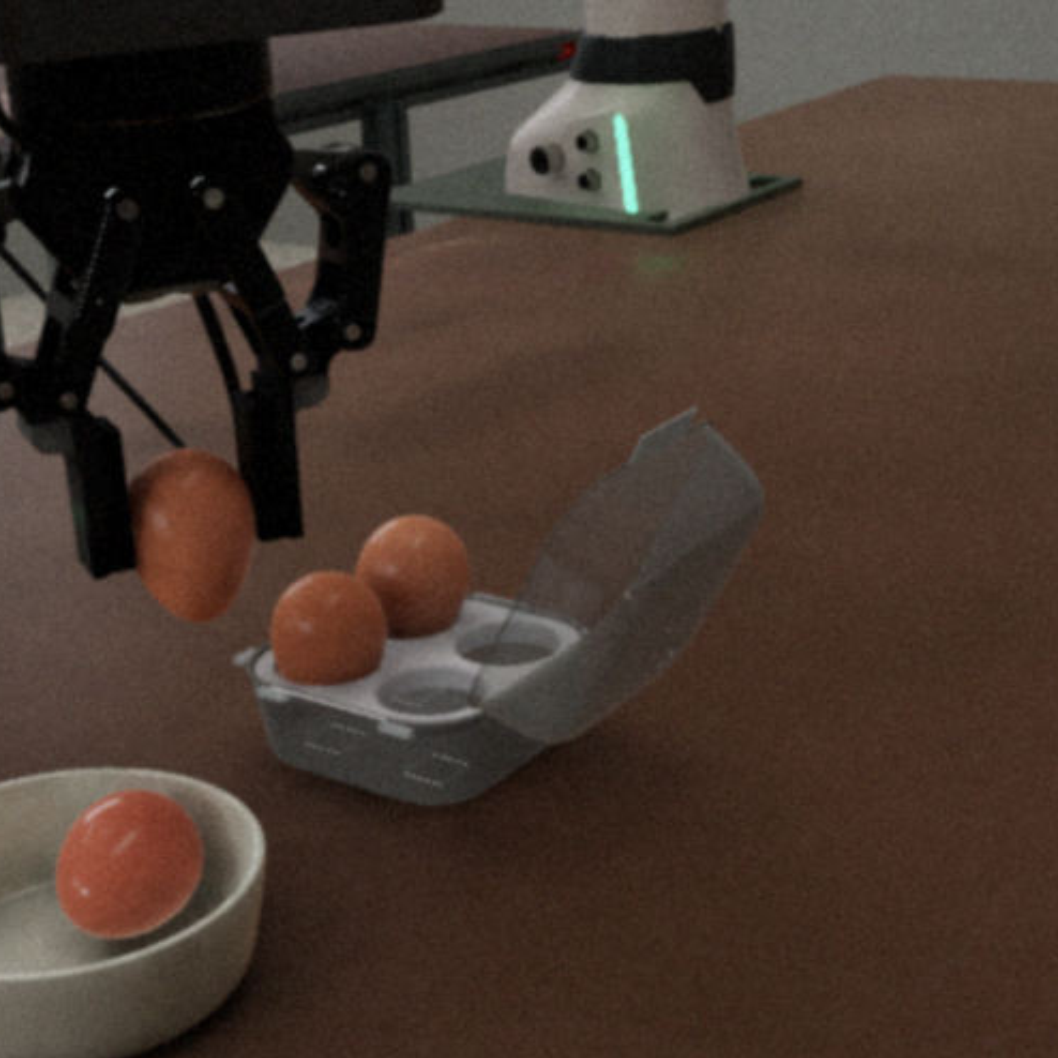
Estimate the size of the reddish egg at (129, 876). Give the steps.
Actual size: about 4.4 cm
Endpoints: (129, 790), (129, 937)
Size in the image = 937 - 790 = 147 px
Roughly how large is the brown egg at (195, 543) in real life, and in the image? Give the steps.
Actual size: about 5.3 cm
Endpoints: (184, 447), (205, 620)
Size in the image = sqrt((205 - 184)^2 + (620 - 447)^2) = 174 px
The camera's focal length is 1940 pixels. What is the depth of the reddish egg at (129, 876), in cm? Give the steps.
Distance from the camera = focal length * actual size / size in the image = 1940 * 4.4 / 147 = 58.1 cm
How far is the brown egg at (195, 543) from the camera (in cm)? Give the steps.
Distance from the camera = focal length * actual size / size in the image = 1940 * 5.3 / 174 = 59.1 cm
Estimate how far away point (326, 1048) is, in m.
0.537
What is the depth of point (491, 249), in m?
1.448
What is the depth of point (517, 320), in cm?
125.4
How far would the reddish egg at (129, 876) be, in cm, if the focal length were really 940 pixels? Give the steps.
Distance from the camera = focal length * actual size / size in the image = 940 * 4.4 / 147 = 28.1 cm
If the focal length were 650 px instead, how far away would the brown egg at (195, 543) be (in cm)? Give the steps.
Distance from the camera = focal length * actual size / size in the image = 650 * 5.3 / 174 = 19.8 cm
